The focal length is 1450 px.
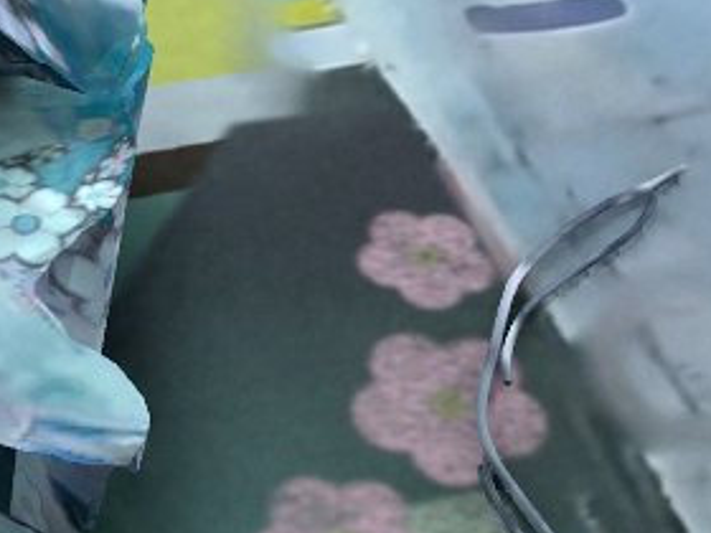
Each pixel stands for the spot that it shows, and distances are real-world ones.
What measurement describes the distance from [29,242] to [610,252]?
0.24 metres

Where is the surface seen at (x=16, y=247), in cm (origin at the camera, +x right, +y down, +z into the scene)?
(-6.2, -0.3, 26.6)

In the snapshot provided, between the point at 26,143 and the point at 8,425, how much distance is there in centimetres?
5.9

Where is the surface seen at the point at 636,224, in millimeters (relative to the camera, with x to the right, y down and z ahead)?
(91, -14, 470)

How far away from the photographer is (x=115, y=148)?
29.6 centimetres

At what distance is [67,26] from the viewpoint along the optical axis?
0.29 meters

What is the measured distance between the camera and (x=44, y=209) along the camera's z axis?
0.902 ft

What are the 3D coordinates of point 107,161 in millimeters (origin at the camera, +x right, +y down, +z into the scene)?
(-49, -21, 292)

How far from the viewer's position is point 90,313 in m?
0.30

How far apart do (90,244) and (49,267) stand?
14 millimetres

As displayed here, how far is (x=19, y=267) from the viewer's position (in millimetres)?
264

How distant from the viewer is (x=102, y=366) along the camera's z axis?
10.74 inches

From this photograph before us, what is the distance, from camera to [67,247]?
27.2 centimetres

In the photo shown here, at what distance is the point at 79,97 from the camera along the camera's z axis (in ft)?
1.04

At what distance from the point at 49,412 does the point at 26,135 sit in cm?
5.9

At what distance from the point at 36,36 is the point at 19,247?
45mm

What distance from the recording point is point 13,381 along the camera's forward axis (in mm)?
262
